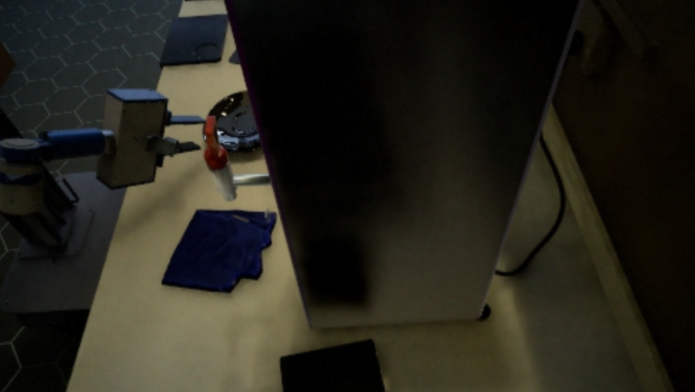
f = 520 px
What's the distance to the blue cloth at 220,253 from the camera position, in centimeters?
approx. 85.5 cm
How far does the dark rectangular slab at 190,45 lie from the point of view of this shot, in centimeters?
approx. 124.6 cm
how far the dark rectangular slab at 190,45 from the blue cloth at 220,253
(in centimeters)
approx. 62.9 cm
